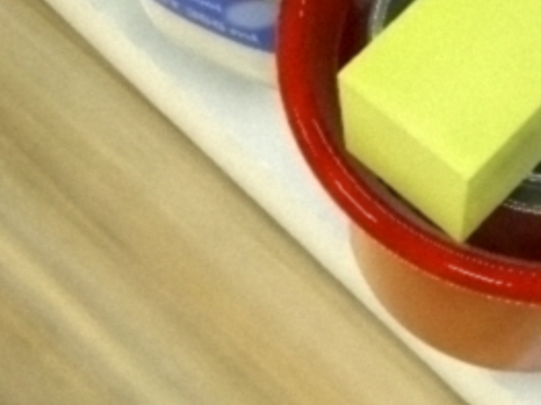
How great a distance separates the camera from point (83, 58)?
32.9cm

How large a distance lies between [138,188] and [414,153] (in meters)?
0.17

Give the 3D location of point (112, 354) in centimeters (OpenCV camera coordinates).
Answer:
(-4.1, 4.0, 29.2)

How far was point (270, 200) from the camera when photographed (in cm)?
28.7

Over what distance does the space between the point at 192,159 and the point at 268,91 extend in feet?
0.16

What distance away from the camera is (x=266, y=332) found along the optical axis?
0.949ft

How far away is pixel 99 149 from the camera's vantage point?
0.32 meters

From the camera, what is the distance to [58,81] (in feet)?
1.07

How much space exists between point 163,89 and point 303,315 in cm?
7.0

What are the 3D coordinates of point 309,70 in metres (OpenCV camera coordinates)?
(0.007, -0.022, 0.184)

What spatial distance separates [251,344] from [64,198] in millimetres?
69

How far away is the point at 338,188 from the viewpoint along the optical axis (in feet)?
0.57

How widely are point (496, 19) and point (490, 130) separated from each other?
0.058 feet

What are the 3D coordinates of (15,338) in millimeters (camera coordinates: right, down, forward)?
(-67, 36, 297)

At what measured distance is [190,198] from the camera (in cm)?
30.7

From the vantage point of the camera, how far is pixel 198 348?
0.950ft

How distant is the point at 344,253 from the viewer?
10.38 inches
